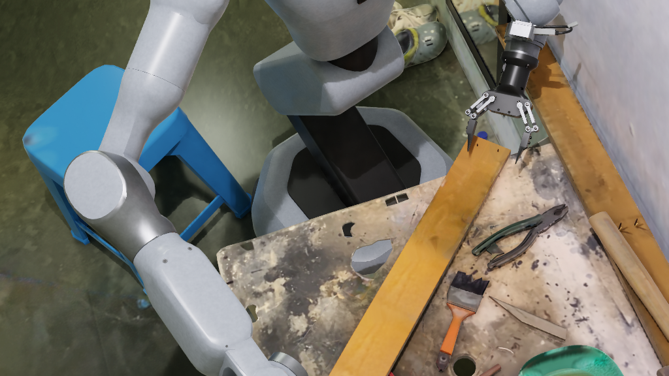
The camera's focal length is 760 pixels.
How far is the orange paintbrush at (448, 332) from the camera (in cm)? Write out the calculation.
Real size ≈ 17.1 cm
Opposite edges: (436, 363), (472, 276)
Size in pixels = √((472 − 436)² + (363 − 276)²) = 94 px
Depth = focal length × real size / size in pixels = 760 × 17.1 / 94 = 138.3 cm
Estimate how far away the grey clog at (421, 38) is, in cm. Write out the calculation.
Real size ≈ 11.7 cm
Opposite edges: (418, 25), (428, 60)
Size in pixels = √((428 − 418)² + (60 − 25)²) = 36 px
Depth = focal length × real size / size in pixels = 760 × 11.7 / 36 = 247.0 cm
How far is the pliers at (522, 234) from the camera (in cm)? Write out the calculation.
Real size ≈ 16.5 cm
Opposite edges: (491, 253), (568, 207)
Size in pixels = √((568 − 491)² + (253 − 207)²) = 90 px
Depth = focal length × real size / size in pixels = 760 × 16.5 / 90 = 139.3 cm
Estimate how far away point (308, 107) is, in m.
1.571
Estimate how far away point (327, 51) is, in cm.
131.4
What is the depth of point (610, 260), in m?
1.319
